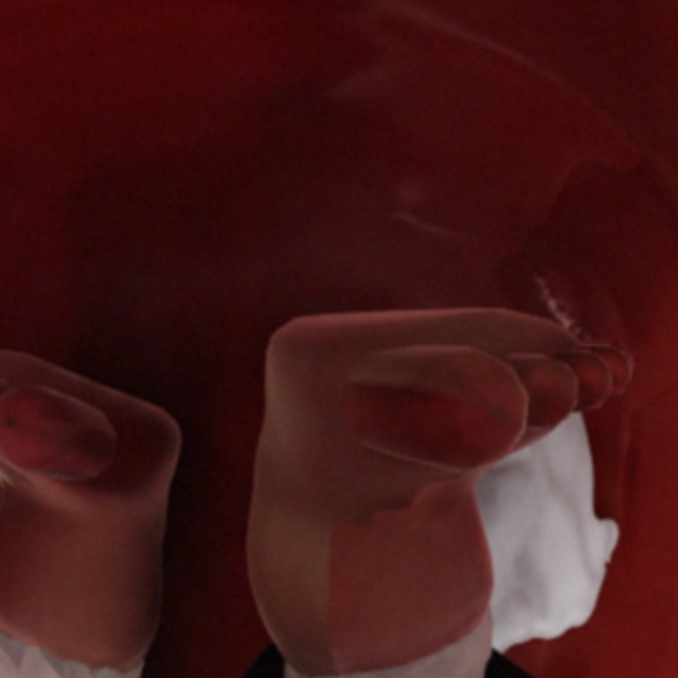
the baby doll located at 421,429 observed depth: 0.040 m
pixel 461,55 depth value: 0.094 m
pixel 187,585 camera depth: 0.128 m
